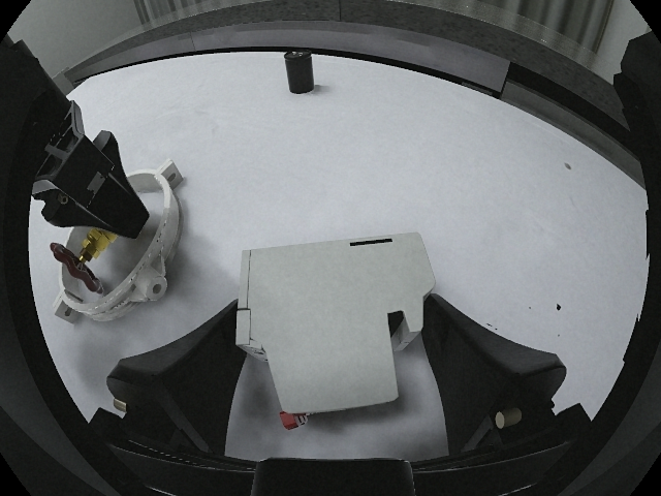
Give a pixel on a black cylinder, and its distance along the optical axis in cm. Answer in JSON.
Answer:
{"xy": [301, 58], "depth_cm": 21.3}

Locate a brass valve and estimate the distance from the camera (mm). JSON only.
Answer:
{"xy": [59, 251], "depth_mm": 102}

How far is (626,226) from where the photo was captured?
0.480 ft

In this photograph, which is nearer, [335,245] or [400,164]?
[335,245]

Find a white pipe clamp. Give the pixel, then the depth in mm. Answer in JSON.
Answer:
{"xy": [156, 261], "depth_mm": 137}

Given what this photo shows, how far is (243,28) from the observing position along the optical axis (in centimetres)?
33.9

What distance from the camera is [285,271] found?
0.104 meters

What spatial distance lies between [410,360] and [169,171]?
0.205 metres

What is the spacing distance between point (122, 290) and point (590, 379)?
0.933 feet

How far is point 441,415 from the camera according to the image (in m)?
0.100

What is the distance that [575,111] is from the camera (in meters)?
0.216

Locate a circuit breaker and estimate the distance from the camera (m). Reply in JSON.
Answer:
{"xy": [332, 350], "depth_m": 0.086}

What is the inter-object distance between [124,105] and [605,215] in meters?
0.667

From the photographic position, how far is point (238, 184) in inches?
7.16

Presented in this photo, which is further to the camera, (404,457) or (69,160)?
(404,457)

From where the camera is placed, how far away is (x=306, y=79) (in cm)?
23.5

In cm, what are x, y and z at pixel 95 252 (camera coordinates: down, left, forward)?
(0.3, 15.6, 12.9)

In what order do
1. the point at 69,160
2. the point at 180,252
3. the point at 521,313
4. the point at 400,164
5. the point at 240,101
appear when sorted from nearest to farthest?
the point at 69,160 → the point at 521,313 → the point at 180,252 → the point at 400,164 → the point at 240,101

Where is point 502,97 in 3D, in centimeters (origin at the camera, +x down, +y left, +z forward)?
(-19.1, -21.8, 25.3)

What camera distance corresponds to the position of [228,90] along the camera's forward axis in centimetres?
27.4

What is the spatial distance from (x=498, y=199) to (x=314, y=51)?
384mm
